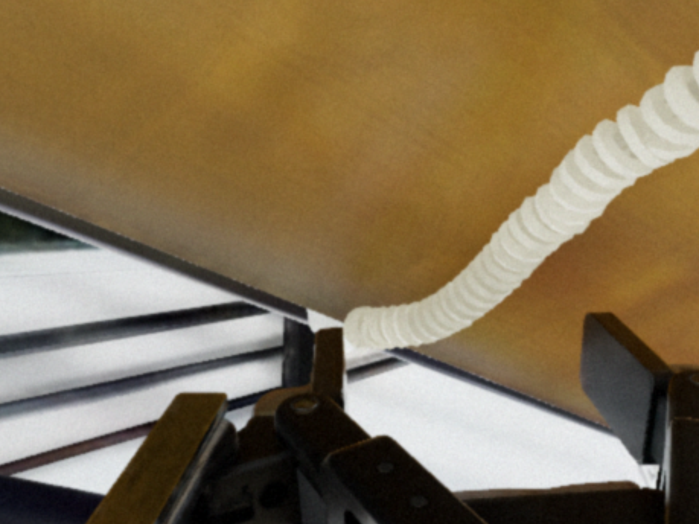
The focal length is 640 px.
The depth at the spot at pixel (x=256, y=512) is 11.4 cm.
The distance between the lens and the spot at pixel (x=559, y=206) is 13.3 cm.
The distance from the camera to the coiled handset cord at (x=593, y=171) comes out to 12.0 cm.
